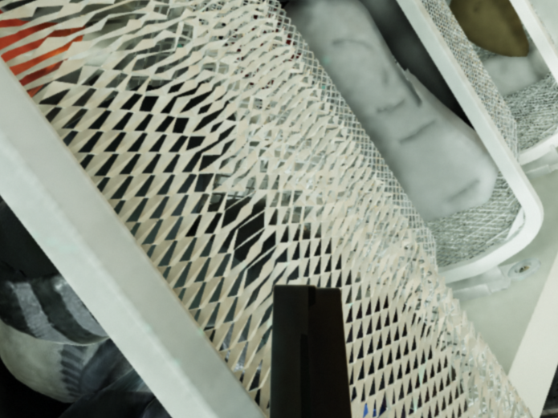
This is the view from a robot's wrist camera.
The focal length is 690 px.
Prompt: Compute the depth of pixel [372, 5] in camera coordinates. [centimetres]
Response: 55.7

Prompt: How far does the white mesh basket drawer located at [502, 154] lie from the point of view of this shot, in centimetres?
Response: 49.0

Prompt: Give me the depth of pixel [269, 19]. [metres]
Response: 0.214

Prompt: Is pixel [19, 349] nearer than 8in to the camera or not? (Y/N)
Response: N

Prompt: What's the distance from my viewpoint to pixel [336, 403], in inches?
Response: 3.6

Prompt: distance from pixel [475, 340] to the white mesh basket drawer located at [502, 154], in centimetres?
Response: 28.2

